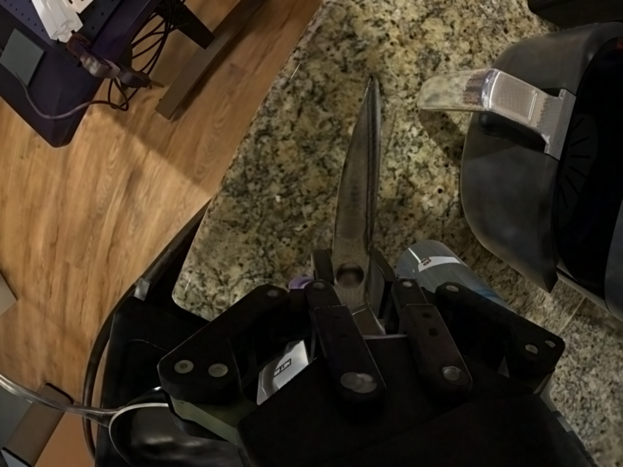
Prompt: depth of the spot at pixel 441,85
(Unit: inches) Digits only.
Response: 8.9

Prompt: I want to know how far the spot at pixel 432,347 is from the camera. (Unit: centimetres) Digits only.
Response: 8.4

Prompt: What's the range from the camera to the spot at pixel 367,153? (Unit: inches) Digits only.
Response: 5.7

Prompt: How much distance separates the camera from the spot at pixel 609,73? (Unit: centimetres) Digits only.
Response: 19.9

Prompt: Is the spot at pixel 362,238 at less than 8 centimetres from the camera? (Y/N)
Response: N

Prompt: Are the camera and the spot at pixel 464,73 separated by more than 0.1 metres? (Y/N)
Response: Y

